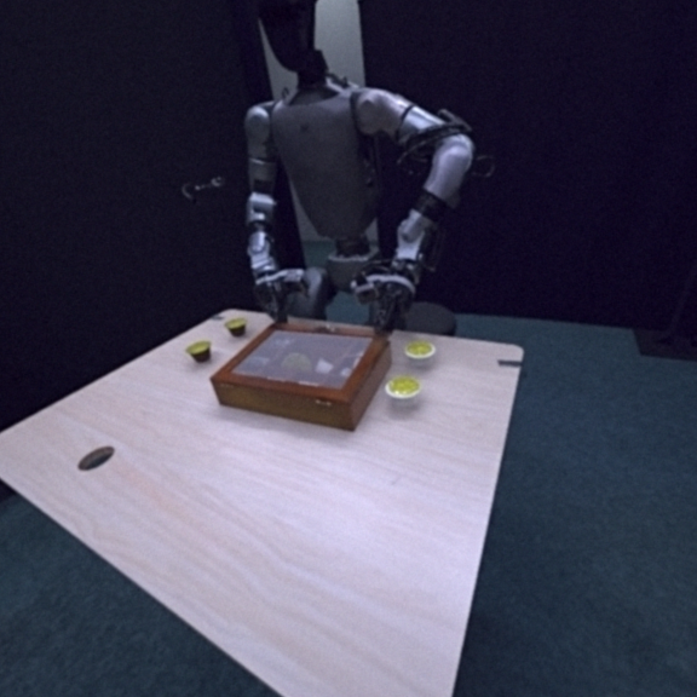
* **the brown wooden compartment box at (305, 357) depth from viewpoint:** 59.5 centimeters.
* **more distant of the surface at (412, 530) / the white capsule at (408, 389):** The white capsule at (408, 389).
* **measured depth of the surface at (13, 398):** 122.4 centimeters.
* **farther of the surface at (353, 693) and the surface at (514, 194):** The surface at (514, 194).
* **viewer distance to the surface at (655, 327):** 171.1 centimeters.
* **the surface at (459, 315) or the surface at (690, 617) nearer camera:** The surface at (690, 617).
